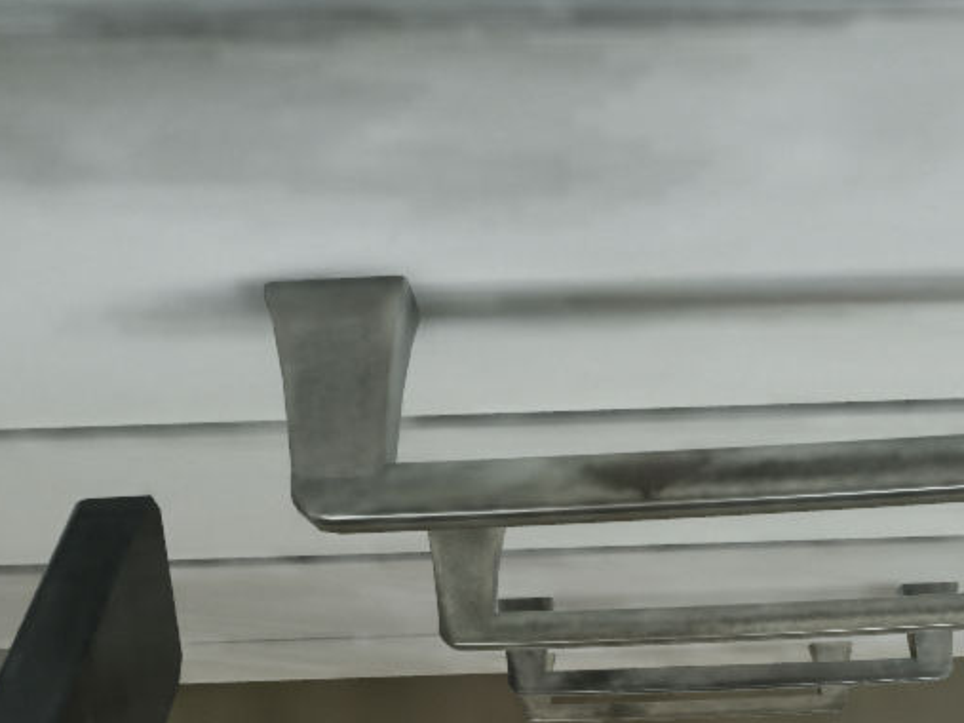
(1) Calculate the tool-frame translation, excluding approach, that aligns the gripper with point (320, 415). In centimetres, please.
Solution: left: 3.8 / down: 1.4
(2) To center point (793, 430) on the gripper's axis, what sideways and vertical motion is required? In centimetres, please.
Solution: right: 3.0 / down: 7.3
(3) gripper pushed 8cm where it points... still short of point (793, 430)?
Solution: yes
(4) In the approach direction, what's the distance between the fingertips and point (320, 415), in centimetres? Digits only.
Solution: 3.6
